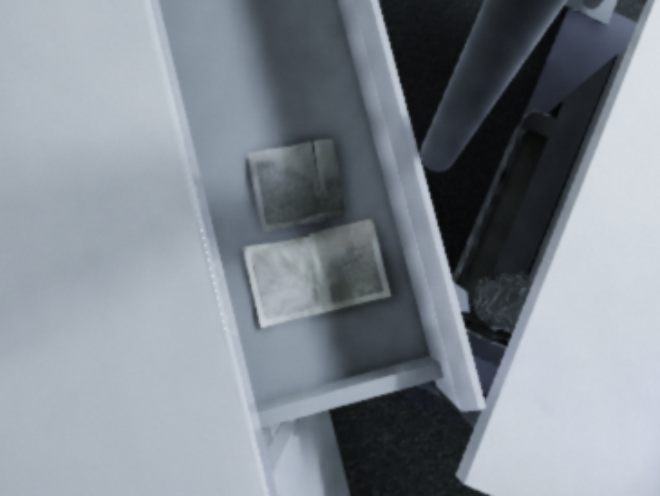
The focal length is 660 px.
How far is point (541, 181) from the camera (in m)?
1.04
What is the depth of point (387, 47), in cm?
51.7
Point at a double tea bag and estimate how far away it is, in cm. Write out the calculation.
Position in the image: (290, 276)
Edge pixels: (251, 287), (381, 257)
Size in pixels = sqrt((381 - 251)^2 + (287 - 257)^2) = 133 px
Physical size: about 12.4 cm
Distance from the camera = focal length * physical size / size in pixels = 660 * 12.4 / 133 = 61.5 cm
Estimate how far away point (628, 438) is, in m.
0.59
